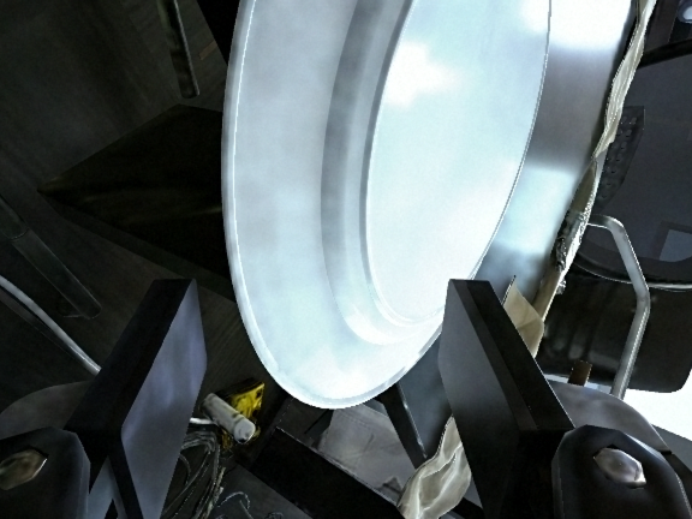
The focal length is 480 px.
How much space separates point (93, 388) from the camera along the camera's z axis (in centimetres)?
6.2

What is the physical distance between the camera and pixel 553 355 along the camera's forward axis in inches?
71.94

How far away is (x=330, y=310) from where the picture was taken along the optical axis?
12.4 centimetres

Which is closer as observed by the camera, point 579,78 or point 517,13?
point 517,13

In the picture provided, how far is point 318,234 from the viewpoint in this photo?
109mm

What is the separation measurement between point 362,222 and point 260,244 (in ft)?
0.09

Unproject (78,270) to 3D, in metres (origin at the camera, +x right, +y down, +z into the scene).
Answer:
(-0.459, 0.020, 0.807)

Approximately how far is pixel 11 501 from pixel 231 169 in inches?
2.25

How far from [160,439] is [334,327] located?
6.4 centimetres

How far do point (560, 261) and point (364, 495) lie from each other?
105.4 centimetres

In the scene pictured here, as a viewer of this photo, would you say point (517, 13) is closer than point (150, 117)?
Yes

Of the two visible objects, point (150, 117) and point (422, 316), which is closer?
point (422, 316)

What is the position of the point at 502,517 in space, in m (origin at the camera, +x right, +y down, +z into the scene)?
(0.021, 0.035, 0.066)

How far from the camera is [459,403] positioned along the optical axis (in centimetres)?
8.5

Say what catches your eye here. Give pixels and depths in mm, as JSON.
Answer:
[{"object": "beige cloth", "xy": [612, 112], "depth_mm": 429}]

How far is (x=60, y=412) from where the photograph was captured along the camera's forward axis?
0.204 feet

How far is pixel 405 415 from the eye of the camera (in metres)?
0.24

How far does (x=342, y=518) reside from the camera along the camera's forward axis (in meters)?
1.23
